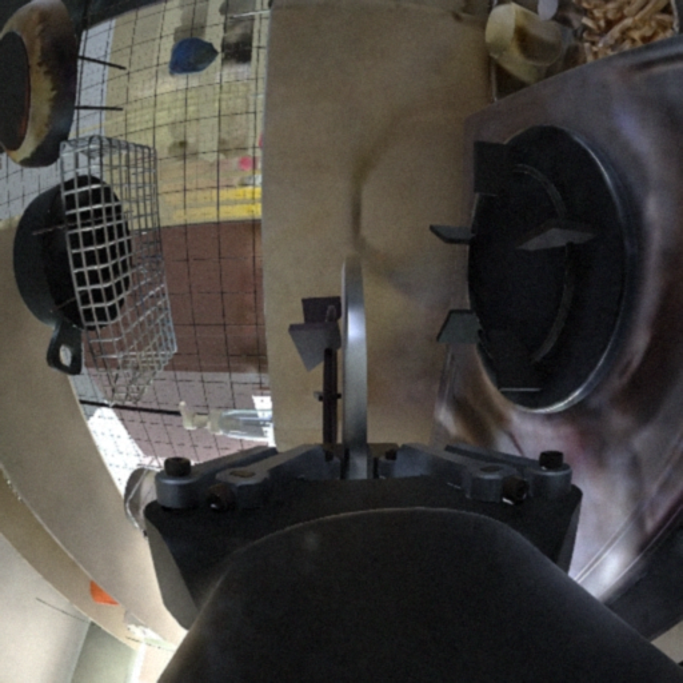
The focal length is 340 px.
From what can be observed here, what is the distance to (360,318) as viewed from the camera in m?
0.152

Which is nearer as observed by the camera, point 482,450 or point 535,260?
point 482,450

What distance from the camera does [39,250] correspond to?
0.256 meters

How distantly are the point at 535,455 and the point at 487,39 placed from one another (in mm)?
459

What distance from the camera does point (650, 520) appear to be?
0.094 meters

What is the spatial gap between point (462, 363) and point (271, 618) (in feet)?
1.228

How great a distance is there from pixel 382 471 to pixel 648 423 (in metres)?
0.132

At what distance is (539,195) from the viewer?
190mm

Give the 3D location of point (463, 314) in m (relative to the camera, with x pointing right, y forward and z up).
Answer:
(0.097, 0.257, 0.022)

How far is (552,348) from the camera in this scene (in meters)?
0.186

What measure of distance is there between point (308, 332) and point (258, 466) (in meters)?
0.111

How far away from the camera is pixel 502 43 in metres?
0.269

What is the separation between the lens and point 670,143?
0.079m

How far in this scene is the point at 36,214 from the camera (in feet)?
0.845

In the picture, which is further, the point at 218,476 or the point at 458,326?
the point at 458,326

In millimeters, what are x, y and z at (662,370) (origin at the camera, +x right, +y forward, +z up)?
(145, 104, -13)

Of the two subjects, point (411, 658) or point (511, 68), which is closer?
point (411, 658)
